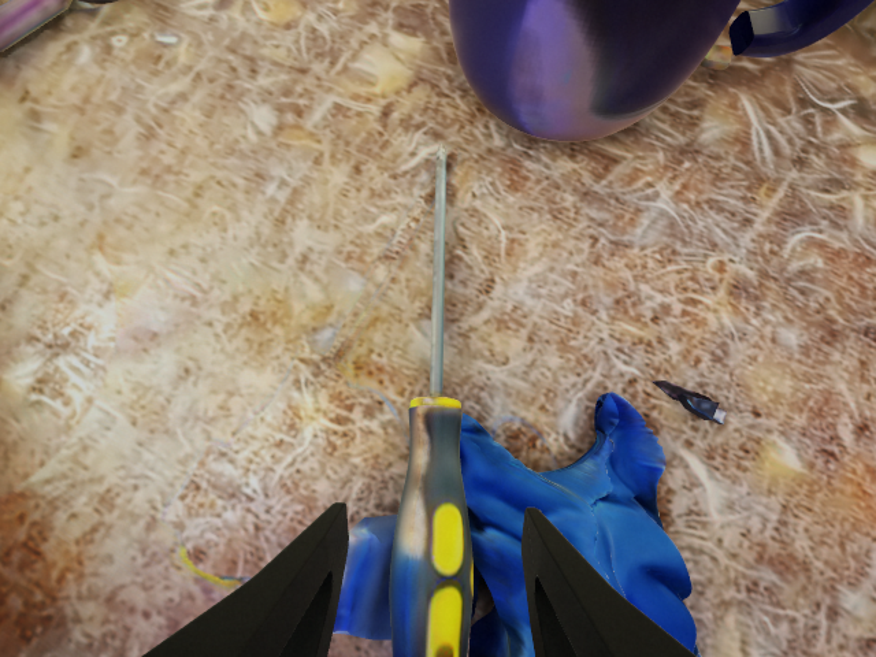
Along its own axes, the gripper should go toward the point at (604, 253) by 9.0 cm to the right and 4.6 cm up.
Relative to where the jaws point in the wrist view, the point at (665, 212) is 6.7 cm up.
The lateral move that lines the hand up with the small black connector at (691, 403) is 12.4 cm to the right.
Measured along the approach axis, the fingertips are short of the small black connector at (691, 403) by 9.6 cm.
Horizontally, the point at (401, 479) is offset from the gripper to the left.
